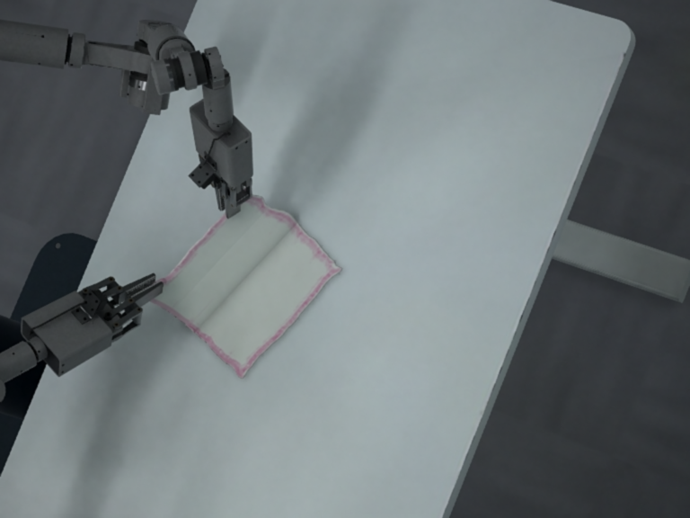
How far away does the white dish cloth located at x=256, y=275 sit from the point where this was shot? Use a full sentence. The picture puts the white dish cloth located at x=256, y=275 at a depth of 3.30 m.
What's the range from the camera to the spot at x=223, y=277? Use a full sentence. The estimated depth of the spot at x=223, y=277 from the camera is 3.29 m.
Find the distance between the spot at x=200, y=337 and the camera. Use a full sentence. The spot at x=200, y=337 sits 3.31 m from the camera.
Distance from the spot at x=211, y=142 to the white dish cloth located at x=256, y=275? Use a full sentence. From the white dish cloth located at x=256, y=275 to the spot at x=211, y=142 it is 0.31 m.
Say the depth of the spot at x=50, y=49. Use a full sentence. From where the picture was taken, the spot at x=50, y=49 is about 3.16 m away.
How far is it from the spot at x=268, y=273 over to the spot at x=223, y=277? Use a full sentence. The estimated distance from the spot at x=223, y=277 to the spot at x=268, y=273 is 0.07 m.
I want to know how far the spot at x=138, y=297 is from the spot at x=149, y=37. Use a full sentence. The Euclidean distance from the spot at x=138, y=297 to the spot at x=149, y=37 measures 0.38 m.
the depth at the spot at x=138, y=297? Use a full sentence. The spot at x=138, y=297 has a depth from the camera of 3.19 m.
